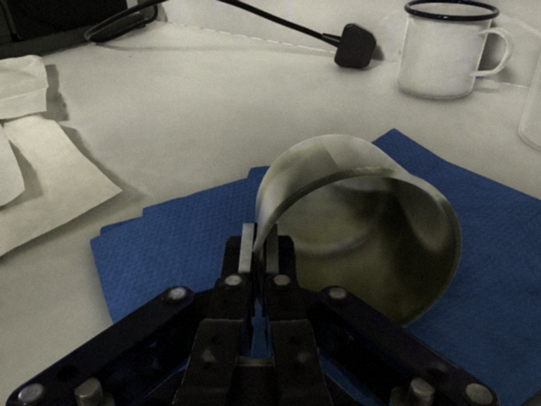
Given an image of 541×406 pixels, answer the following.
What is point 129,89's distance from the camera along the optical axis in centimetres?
47.5

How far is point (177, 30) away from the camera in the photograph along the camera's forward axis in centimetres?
69.9

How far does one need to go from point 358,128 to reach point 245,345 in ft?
0.97

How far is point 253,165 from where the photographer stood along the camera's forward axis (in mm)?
334

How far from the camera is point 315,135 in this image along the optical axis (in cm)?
37.8

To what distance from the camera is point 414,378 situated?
0.360 ft

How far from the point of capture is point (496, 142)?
367 mm

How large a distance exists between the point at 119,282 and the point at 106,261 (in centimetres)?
2.0

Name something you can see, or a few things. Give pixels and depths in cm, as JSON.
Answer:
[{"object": "white mug", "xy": [451, 27], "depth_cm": 40.5}]

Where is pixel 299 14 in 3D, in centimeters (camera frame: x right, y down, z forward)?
(4.1, -26.8, 59.5)

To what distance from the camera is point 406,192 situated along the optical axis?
0.21 m

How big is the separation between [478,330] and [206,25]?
0.65 m

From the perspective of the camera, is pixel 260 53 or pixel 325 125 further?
pixel 260 53

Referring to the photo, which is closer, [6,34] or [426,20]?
[426,20]

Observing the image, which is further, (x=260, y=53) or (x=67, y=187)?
(x=260, y=53)

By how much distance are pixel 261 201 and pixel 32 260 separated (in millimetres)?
151

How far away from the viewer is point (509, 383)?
167mm

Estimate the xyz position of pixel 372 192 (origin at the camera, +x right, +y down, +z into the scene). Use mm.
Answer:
(55, -6, 223)
